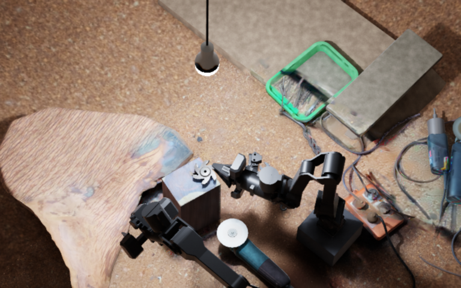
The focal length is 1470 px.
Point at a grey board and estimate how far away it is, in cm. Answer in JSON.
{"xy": [354, 105], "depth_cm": 454.1}
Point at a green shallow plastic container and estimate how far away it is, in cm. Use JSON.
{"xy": [331, 79], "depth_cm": 467.8}
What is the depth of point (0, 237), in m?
4.439
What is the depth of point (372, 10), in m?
4.830
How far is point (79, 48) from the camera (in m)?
4.741
